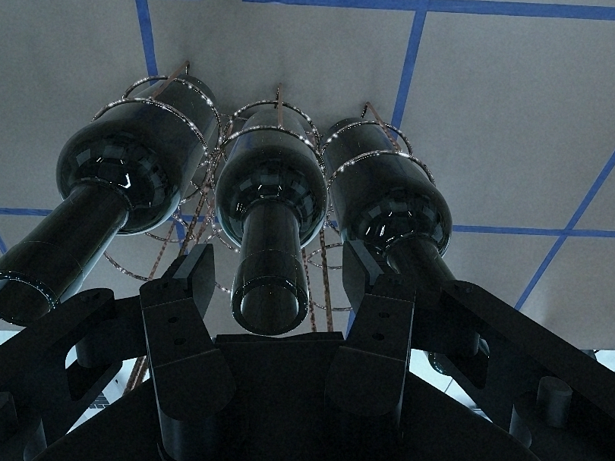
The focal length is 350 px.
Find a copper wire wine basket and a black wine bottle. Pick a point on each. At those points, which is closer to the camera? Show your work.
Copper wire wine basket: pixel (219, 149), depth ≈ 24.7 cm
Black wine bottle: pixel (264, 217), depth ≈ 16.7 cm
Comparison: 16.7 < 24.7
Answer: black wine bottle
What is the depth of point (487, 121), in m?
0.355
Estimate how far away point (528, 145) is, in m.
0.369
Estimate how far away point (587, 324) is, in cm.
53.7
